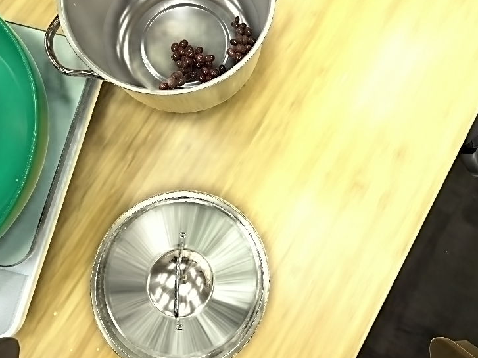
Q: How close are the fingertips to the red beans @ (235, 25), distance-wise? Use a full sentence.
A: Distance from the claw tips to the red beans @ (235, 25) is estimated at 18.6 centimeters.
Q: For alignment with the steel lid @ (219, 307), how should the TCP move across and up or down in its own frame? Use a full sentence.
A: It's 0.9 centimeters to the left and 4.3 centimeters down in the gripper's frame.
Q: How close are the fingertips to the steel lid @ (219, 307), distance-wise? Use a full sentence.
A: Distance from the claw tips to the steel lid is estimated at 11.8 centimeters.
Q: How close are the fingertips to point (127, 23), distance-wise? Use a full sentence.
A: Distance from the claw tips to point (127, 23) is estimated at 21.0 centimeters.
